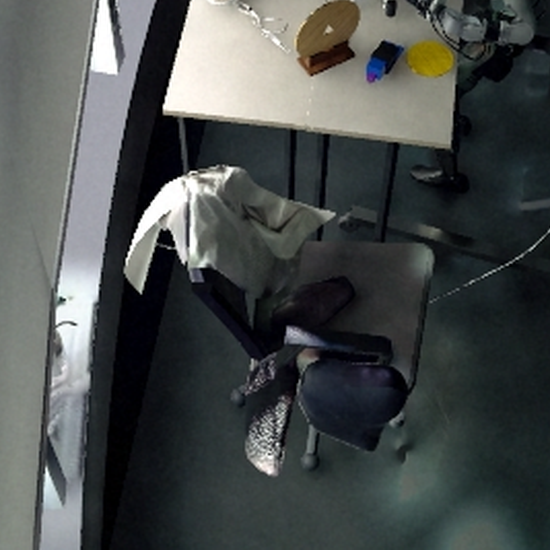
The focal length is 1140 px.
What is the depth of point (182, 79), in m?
3.150
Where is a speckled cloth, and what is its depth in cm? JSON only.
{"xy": [266, 419], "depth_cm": 287.3}
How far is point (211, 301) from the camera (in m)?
2.750
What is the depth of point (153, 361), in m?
3.532
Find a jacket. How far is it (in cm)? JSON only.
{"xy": [250, 242], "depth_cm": 297.0}
